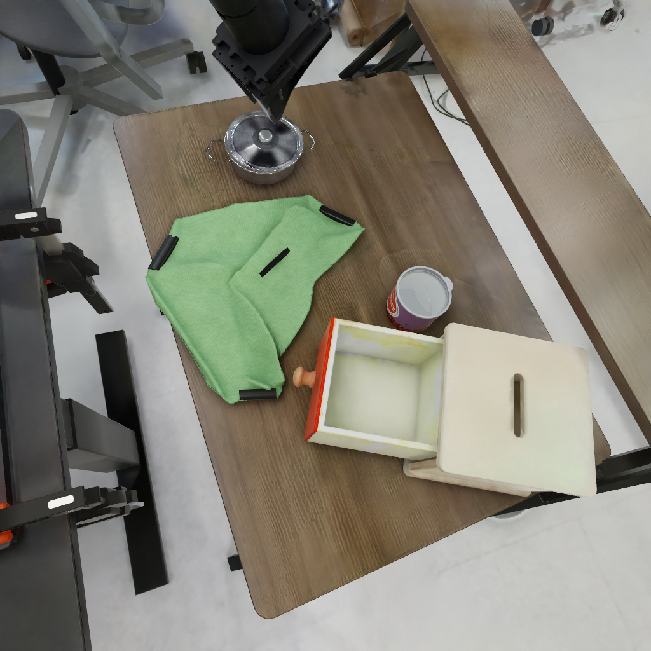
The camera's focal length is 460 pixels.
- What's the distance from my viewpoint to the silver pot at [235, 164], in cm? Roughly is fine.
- 59 centimetres
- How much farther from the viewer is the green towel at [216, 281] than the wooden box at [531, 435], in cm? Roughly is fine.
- 12 centimetres
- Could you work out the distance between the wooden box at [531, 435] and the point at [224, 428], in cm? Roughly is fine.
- 31 centimetres
